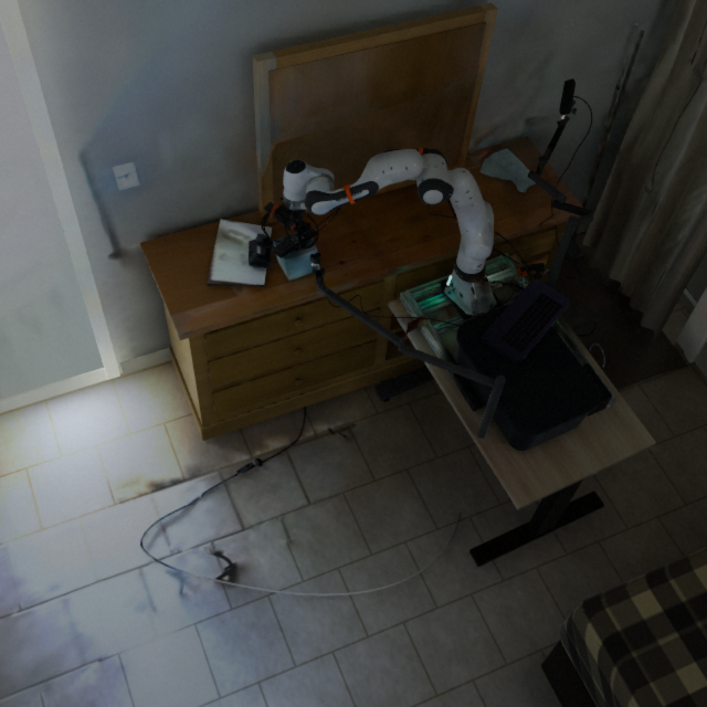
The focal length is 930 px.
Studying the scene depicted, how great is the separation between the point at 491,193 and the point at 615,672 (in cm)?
195.9

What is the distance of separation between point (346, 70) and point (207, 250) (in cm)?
89.9

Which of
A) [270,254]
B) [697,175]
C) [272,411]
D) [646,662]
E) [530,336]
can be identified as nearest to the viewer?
[646,662]

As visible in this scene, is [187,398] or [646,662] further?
[187,398]

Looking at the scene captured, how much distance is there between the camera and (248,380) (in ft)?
12.863

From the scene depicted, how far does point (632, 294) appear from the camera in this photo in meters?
4.643

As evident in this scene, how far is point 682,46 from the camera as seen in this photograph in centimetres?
373.8

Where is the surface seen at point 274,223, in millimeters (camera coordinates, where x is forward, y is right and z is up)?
(3777, -320, 526)

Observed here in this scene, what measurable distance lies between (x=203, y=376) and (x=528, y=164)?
167.1 cm

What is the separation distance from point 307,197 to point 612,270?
2.088 metres

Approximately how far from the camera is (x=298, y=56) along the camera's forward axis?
3161 millimetres

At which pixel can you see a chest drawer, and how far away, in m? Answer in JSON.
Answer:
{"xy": [223, 398], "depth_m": 3.933}

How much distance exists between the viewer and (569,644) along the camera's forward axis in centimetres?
323.3

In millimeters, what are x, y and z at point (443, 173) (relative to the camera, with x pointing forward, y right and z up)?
(3198, 309, 616)

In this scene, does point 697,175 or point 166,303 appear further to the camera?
point 697,175

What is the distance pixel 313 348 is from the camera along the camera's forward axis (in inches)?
154.03

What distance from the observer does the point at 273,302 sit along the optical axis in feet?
11.637

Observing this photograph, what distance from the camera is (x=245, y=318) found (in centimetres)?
352.0

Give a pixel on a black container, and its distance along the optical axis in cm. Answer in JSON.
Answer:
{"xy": [551, 370], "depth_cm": 336.9}

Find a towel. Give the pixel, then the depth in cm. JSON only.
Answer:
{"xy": [515, 167], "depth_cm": 402.7}
